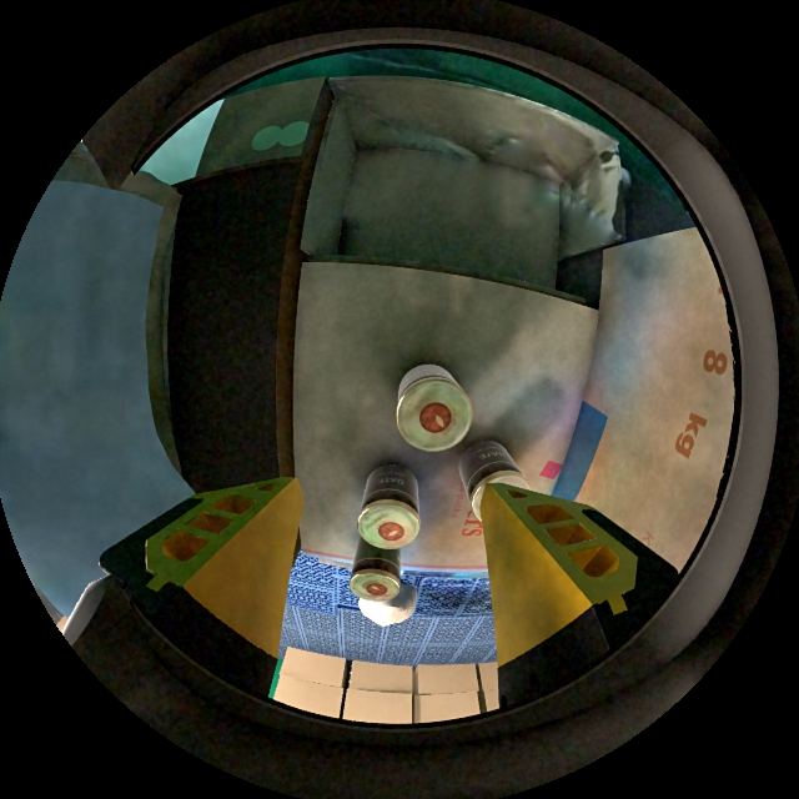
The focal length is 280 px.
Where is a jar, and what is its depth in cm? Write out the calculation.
Location: (441, 421)
Opposite edges: (403, 438), (458, 383)
Apparent size = √((458 - 403)² + (438 - 383)²) = 78 px
Physical size ≈ 4.9 cm
Depth = focal length · physical size / apparent size = 280 · 4.9 / 78 = 17.6 cm
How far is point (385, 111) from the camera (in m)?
0.18
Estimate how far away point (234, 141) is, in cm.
14.4
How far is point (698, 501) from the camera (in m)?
0.09
